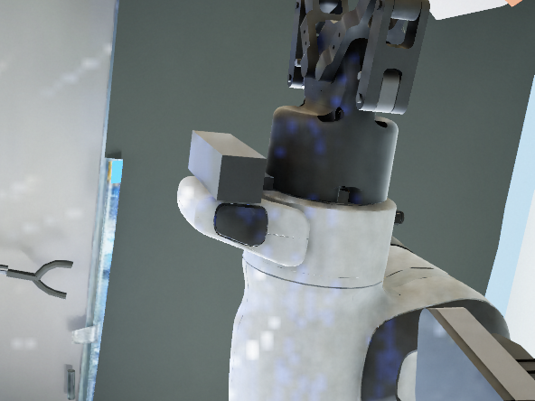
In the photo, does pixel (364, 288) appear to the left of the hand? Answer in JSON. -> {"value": false}
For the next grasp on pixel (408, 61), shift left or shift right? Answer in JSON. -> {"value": "right"}
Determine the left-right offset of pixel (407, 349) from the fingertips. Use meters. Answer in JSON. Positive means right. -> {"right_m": 0.135}
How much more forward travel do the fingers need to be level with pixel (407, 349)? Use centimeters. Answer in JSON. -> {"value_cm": 29.5}
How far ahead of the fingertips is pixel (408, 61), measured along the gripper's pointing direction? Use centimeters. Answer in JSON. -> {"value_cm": 27.2}
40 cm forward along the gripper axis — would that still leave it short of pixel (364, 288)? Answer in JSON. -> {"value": false}
